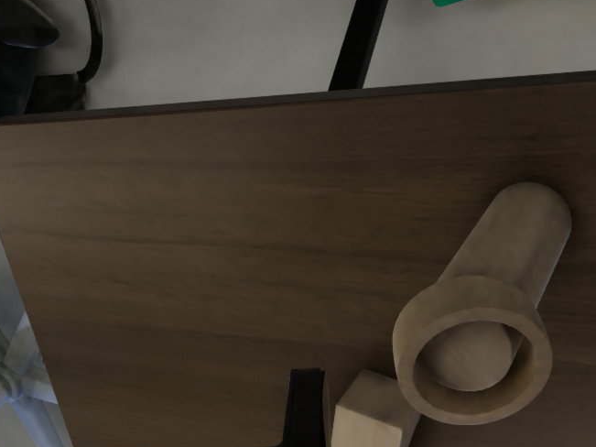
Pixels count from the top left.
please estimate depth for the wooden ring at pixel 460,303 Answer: Close to 20.9 cm.
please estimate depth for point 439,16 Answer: Close to 99.9 cm.
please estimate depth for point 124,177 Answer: Close to 37.5 cm.
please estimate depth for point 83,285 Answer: Close to 41.6 cm.
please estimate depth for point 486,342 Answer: Close to 21.9 cm.
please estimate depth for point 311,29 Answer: Close to 108.2 cm.
